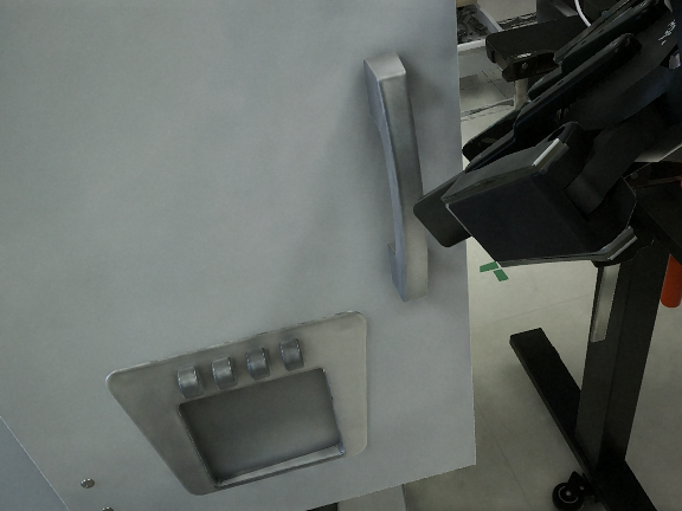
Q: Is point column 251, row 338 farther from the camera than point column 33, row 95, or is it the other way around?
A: Point column 251, row 338
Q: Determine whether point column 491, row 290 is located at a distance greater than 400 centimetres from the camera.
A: No
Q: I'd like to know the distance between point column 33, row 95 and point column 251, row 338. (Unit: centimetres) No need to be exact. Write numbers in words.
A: Sixteen centimetres
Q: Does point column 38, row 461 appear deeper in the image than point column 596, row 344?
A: No
